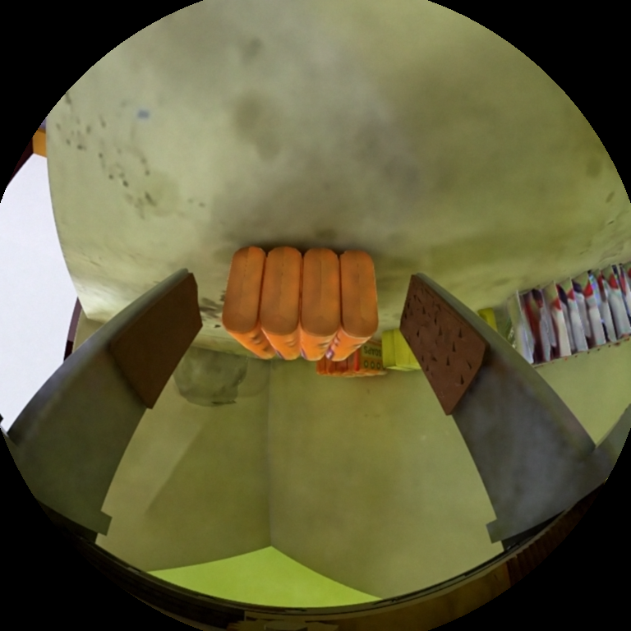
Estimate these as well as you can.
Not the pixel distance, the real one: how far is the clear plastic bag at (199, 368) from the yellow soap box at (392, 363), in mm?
270 mm
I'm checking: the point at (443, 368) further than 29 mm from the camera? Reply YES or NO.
YES
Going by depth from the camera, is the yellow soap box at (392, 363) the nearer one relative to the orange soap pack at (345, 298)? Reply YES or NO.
NO
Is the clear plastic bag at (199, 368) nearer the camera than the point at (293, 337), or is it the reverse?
the point at (293, 337)
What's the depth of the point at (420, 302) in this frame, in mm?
76 mm
